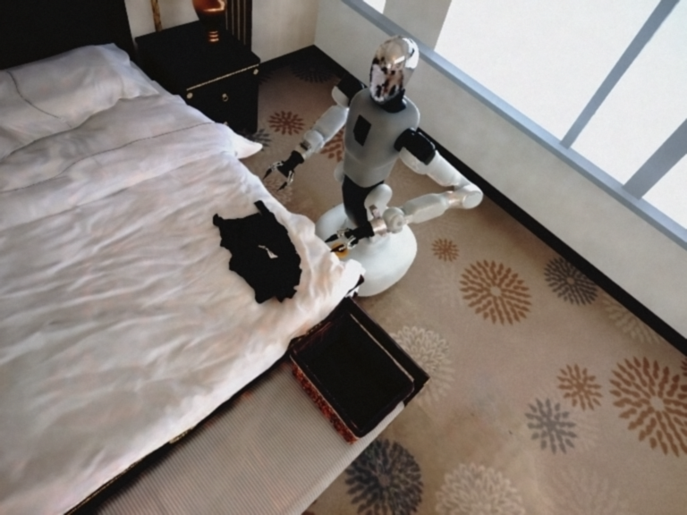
**Question:** Determine the distance from the rectangular basket near (343, 382) to the bedside lamp near (207, 11). Reply in plain English.
**Answer:** Looks like 2.23 m.

**Question:** Give the depth of the point at (2, 511) relative to the camera. Reply in plain English.
**Answer:** Its depth is about 1.37 m.

**Question:** Is the bedside lamp near (207, 11) farther from the camera than the rectangular basket near (343, 382), or is it the other way around? Reply in plain English.
**Answer:** The bedside lamp.

**Question:** Is the point at (38, 460) nearer to the camera than the point at (506, 246), or the other way round? Reply in plain English.
**Answer:** The point at (38, 460) is nearer.

**Question:** The point at (1, 308): more than 4 m from the lens or not? Return a boolean.
**Answer:** False

**Question:** Looking from the camera, how much further away is the point at (2, 147) than the point at (29, 364)? Reply in plain English.
**Answer:** That's about 0.48 m.

**Question:** At what distance from the camera does the point at (16, 100) appear? Reply in plain English.
**Answer:** The camera is 2.30 m from the point at (16, 100).

